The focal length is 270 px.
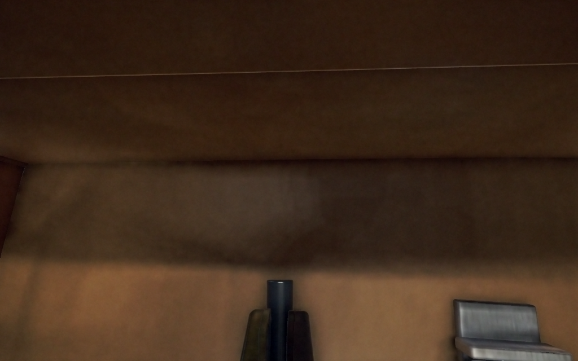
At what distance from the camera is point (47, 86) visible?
63mm

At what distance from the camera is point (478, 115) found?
0.078 meters

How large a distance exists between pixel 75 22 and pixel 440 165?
12.2 cm

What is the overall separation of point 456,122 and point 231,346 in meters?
0.108

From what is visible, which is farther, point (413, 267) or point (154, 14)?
point (413, 267)

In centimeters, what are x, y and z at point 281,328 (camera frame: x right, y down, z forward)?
(-0.2, 5.0, 9.2)

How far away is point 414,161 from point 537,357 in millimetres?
75

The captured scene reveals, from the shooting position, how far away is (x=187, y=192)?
0.377ft

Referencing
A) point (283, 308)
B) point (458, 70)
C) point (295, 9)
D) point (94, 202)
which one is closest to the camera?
point (295, 9)

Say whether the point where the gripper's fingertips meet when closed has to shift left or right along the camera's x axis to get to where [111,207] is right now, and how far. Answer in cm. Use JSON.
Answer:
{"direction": "left", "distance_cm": 7.1}

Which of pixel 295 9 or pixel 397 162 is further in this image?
pixel 397 162

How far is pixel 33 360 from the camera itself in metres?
0.102

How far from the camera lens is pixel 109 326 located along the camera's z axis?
0.340 feet

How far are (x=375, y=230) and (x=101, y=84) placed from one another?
0.100 m

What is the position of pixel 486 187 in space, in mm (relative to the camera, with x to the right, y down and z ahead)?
(81, 3, 112)

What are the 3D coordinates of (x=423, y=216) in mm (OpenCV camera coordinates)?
(54, 14, 110)

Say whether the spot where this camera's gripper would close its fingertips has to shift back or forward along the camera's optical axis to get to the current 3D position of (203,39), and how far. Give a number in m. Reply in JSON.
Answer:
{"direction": "back", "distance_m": 0.058}

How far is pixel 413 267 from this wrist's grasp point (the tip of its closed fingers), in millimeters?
56

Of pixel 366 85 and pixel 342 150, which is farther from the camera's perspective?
pixel 342 150

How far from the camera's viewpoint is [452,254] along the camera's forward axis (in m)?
0.106

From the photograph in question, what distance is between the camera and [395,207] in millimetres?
111

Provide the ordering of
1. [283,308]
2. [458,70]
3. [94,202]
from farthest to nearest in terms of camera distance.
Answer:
[94,202], [283,308], [458,70]

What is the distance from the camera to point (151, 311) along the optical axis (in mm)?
105

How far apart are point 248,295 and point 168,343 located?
34mm

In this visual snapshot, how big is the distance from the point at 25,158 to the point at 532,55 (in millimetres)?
163

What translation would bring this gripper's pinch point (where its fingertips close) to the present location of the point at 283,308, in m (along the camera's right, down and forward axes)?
(0.002, -0.008, 0.000)

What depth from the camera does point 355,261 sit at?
0.107 m
